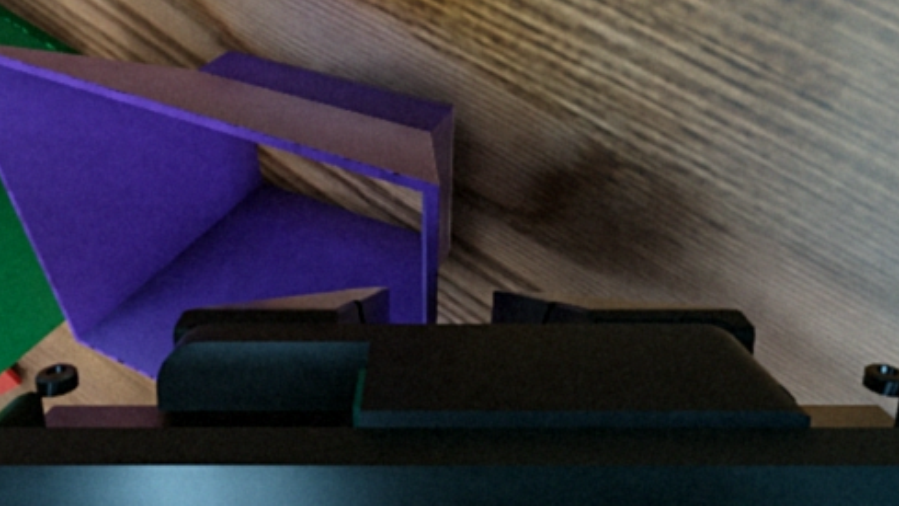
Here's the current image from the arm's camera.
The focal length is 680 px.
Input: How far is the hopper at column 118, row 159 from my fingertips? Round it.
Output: approx. 0.12 meters
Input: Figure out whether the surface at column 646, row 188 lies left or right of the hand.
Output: right
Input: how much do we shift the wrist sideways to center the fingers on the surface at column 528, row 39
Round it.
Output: right by 0.02 meters
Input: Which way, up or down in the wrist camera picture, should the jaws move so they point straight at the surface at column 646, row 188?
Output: up
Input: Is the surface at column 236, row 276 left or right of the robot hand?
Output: left
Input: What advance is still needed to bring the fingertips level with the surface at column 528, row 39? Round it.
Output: approx. 0.03 meters
